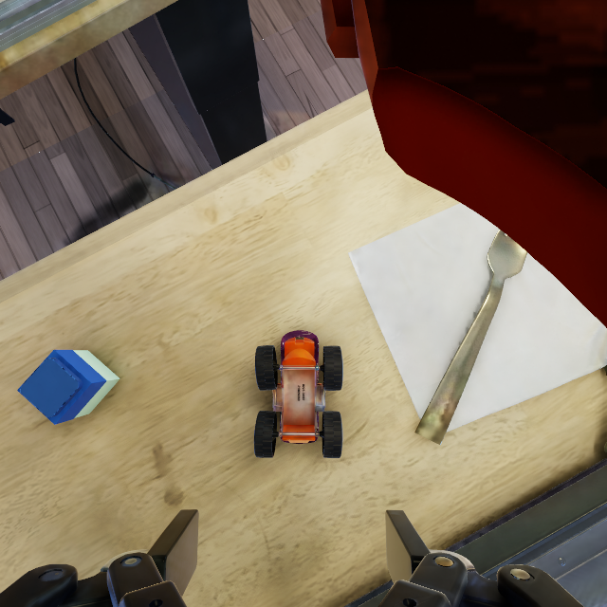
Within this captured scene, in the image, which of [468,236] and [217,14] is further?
[217,14]

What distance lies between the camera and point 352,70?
50.90 inches

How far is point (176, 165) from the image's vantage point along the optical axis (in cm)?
125.3

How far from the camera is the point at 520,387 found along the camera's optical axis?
0.274 meters

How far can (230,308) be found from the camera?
282 millimetres

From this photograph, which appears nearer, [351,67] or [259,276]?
[259,276]

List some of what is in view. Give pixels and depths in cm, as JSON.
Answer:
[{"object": "orange toy car", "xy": [298, 426], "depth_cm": 25.3}, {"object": "metal fork", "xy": [432, 428], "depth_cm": 26.9}, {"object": "blue toy block", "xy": [52, 379], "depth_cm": 23.3}]

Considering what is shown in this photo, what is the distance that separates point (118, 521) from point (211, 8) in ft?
1.649

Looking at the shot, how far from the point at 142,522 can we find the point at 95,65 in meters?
1.512

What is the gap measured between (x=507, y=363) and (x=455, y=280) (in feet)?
0.227

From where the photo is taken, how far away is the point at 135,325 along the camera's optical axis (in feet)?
0.921

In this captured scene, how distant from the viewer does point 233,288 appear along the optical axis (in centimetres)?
28.4

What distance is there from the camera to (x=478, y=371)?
276 millimetres

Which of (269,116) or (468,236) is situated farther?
(269,116)

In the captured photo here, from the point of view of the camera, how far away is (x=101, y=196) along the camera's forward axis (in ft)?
4.068

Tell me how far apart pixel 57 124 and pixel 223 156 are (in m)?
0.919

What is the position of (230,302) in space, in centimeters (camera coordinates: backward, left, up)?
(-28.3, 5.3, 0.1)

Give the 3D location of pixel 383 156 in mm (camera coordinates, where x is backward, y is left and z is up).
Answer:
(-297, -61, 112)
